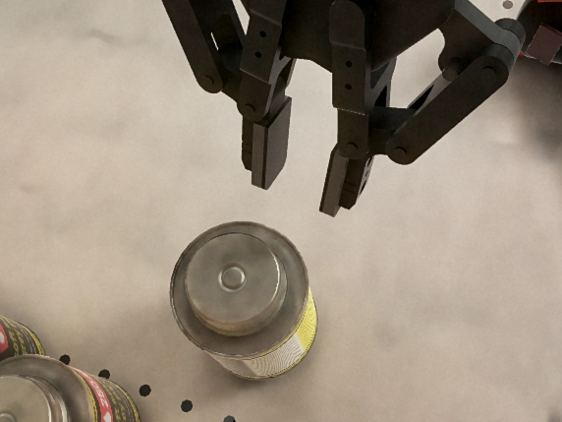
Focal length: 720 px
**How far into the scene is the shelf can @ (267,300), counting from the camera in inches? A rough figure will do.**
Around 12 inches

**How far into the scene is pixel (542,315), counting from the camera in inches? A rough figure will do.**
Around 15 inches

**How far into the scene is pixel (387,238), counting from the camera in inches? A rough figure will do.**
Around 16 inches

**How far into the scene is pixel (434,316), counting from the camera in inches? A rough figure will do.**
Around 16 inches

